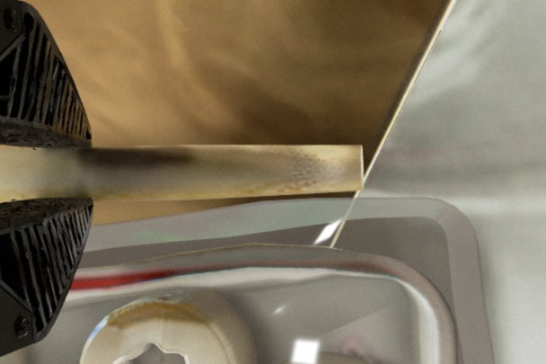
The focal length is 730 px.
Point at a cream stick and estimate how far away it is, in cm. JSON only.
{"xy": [186, 172], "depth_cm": 18.5}
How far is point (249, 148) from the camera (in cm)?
18.6
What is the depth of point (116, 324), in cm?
24.7
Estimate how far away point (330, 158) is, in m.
0.182
